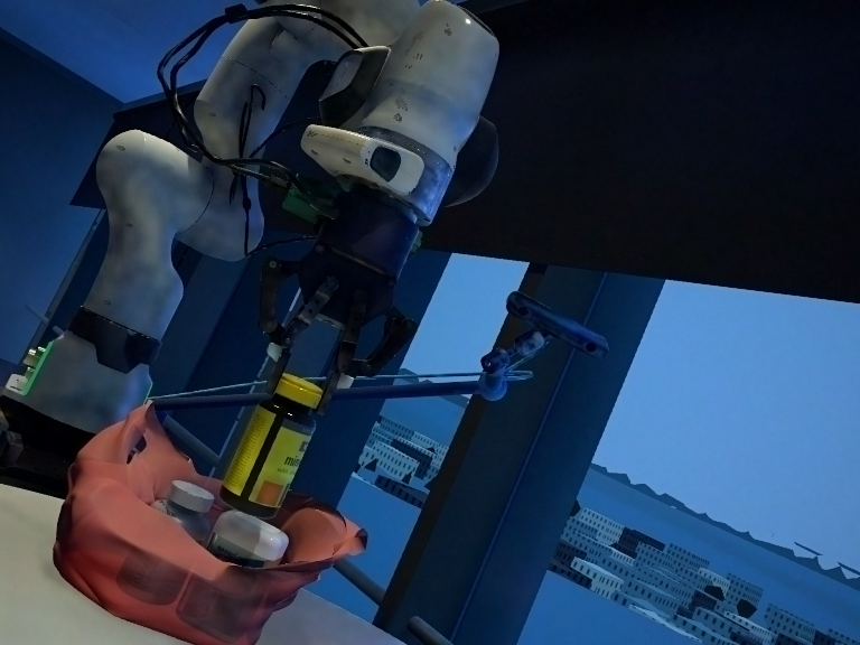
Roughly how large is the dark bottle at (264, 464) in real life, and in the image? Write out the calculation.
Actual size ~ 9.3 cm
Edge pixels: (243, 512), (293, 401)
Size in the image = sqrt((293 - 243)**2 + (512 - 401)**2) = 122 px
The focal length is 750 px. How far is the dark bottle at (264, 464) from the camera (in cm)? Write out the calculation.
Distance from the camera = focal length * actual size / size in the image = 750 * 9.3 / 122 = 57.2 cm
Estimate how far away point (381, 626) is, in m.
1.59
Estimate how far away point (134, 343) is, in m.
0.99
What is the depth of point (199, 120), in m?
1.04
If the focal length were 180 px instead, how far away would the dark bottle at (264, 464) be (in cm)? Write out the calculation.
Distance from the camera = focal length * actual size / size in the image = 180 * 9.3 / 122 = 13.7 cm
